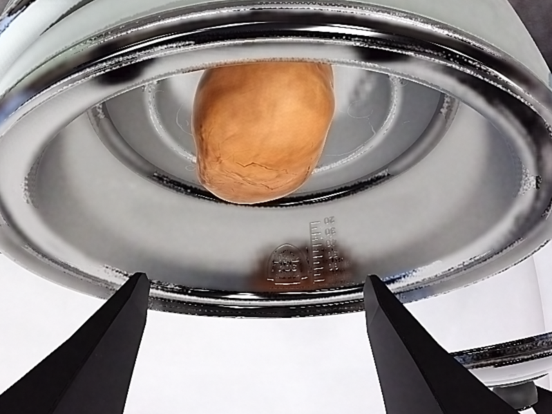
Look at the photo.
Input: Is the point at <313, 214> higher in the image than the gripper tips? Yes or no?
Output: yes
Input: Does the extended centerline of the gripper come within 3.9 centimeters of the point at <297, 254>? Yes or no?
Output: no
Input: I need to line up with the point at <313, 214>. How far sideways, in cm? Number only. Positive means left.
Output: -3.8
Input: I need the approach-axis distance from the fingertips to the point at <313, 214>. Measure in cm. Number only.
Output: 11.4
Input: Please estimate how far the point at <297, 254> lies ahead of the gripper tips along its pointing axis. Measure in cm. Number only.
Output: 8.7
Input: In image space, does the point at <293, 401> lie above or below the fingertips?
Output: below
